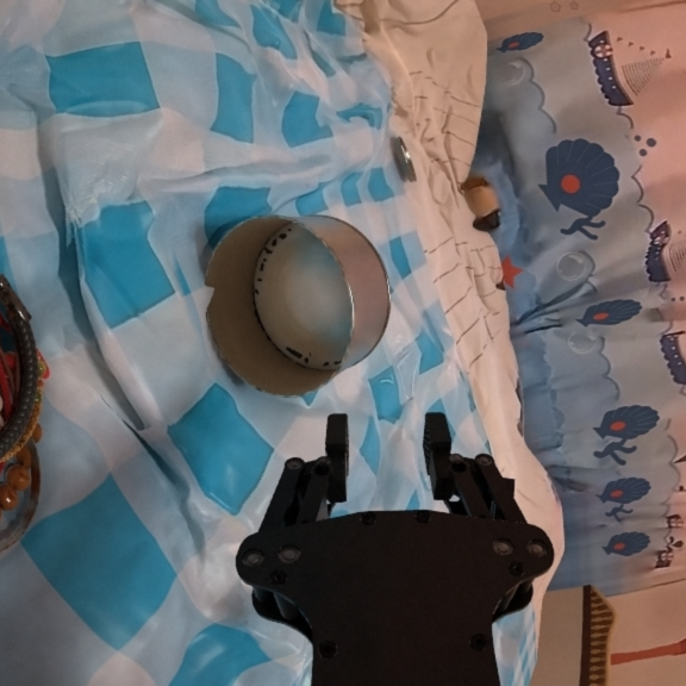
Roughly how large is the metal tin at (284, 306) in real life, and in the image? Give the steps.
Real size ≈ 11.1 cm
Edges: (208, 306), (390, 306)
Size in the image = 390 - 208 = 182 px
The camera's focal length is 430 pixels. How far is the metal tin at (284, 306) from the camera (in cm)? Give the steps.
Depth = focal length · real size / size in the image = 430 · 11.1 / 182 = 26.2 cm
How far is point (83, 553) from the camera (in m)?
0.131
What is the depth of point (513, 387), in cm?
99.0
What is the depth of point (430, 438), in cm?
15.5
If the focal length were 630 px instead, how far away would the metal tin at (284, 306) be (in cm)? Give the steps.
Depth = focal length · real size / size in the image = 630 · 11.1 / 182 = 38.4 cm
